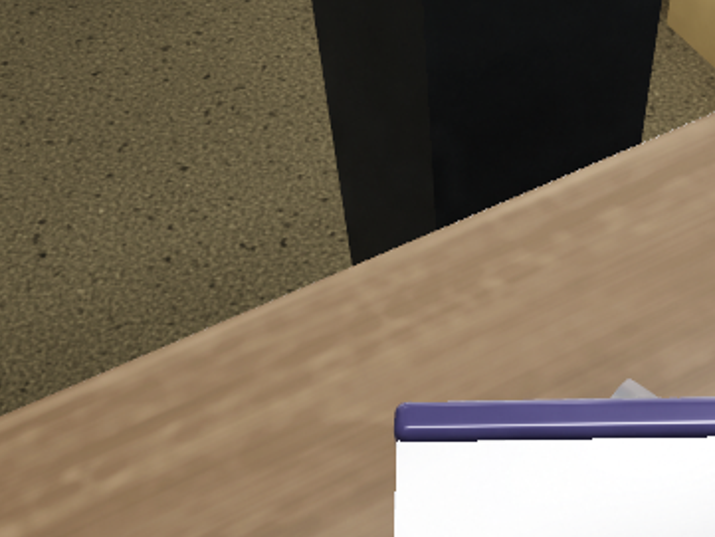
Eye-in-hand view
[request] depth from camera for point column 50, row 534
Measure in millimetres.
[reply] 217 mm.
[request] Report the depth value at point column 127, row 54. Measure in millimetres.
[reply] 1752 mm.
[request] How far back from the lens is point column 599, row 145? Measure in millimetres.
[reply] 638 mm.
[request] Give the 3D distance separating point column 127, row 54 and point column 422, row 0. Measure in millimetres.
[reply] 1317 mm.
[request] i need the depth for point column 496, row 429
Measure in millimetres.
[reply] 130 mm.
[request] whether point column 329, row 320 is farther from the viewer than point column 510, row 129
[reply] No.
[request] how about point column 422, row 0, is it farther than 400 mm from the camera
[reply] Yes.
